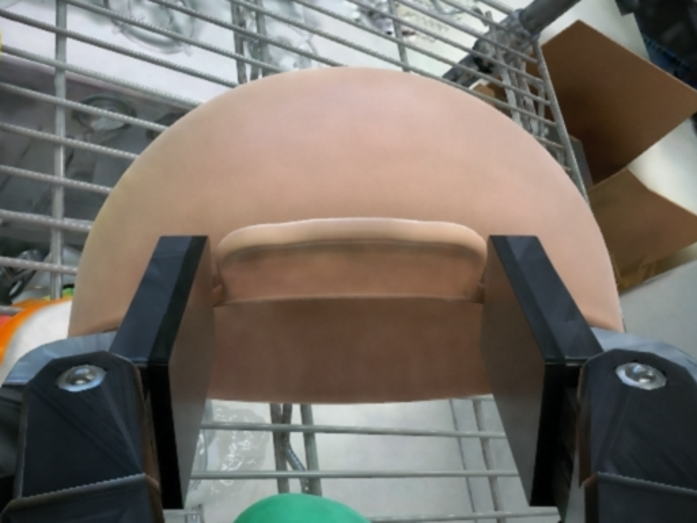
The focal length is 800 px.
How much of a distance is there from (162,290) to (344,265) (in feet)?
0.088

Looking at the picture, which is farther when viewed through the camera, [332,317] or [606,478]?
[332,317]

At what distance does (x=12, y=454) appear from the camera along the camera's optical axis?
0.261 ft

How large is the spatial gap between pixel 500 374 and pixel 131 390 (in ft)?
0.186

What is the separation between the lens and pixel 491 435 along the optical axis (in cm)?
42.6

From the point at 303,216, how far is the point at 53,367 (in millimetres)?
55

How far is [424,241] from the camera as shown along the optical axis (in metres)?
0.110

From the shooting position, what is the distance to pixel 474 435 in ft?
1.374

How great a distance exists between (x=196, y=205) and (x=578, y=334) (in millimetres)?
68

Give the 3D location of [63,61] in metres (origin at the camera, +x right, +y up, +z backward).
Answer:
(-0.129, 0.090, -0.359)

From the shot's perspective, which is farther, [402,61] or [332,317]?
[402,61]

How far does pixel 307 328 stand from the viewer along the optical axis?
0.240 metres

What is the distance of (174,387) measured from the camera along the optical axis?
3.70 inches

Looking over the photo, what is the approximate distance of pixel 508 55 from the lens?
64.2cm

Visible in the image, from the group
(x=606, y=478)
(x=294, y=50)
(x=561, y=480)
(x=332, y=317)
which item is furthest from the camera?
(x=294, y=50)

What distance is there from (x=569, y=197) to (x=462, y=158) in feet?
0.088

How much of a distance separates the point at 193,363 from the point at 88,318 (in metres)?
0.046

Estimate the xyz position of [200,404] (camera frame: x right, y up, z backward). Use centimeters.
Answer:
(-2.1, -2.0, -11.4)

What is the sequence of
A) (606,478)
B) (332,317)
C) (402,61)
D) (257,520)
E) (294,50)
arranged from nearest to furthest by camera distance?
(606,478)
(332,317)
(257,520)
(294,50)
(402,61)

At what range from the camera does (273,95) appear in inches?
5.87

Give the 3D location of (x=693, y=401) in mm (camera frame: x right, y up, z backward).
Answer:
(34, -14, -80)

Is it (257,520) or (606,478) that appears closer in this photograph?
(606,478)

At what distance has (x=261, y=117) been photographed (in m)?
0.144
